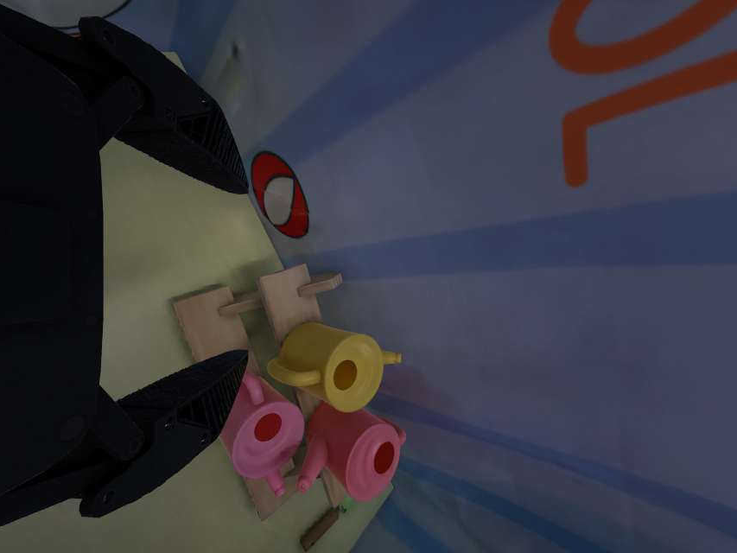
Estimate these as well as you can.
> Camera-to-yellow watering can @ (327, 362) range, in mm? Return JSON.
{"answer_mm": 339}
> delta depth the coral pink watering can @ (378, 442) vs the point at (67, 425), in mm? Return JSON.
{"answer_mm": 332}
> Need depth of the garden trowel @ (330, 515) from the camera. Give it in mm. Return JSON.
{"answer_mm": 621}
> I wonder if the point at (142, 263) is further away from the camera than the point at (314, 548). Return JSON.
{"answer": false}
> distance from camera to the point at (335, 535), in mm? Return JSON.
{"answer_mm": 652}
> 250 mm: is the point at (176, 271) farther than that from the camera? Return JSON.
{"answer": true}
